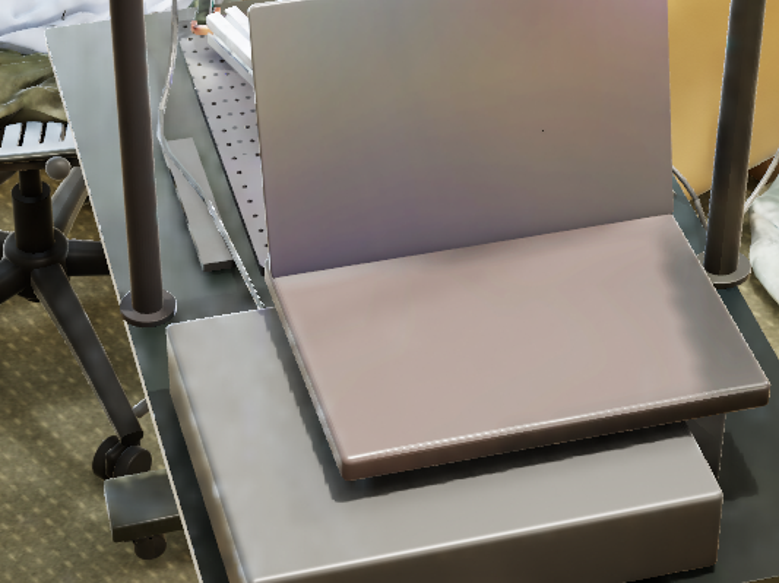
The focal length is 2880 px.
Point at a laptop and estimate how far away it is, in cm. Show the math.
Position in the image: (515, 164)
Opposite edges: (267, 248), (672, 175)
Size in the image = sqrt((672 - 267)^2 + (248 - 175)^2) = 412 px
True size ≈ 39.9 cm
Distance = focal length * true size / size in the image = 2880 * 39.9 / 412 = 278.9 cm
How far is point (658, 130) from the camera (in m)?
2.744
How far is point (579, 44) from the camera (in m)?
2.688
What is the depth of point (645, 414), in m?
2.563
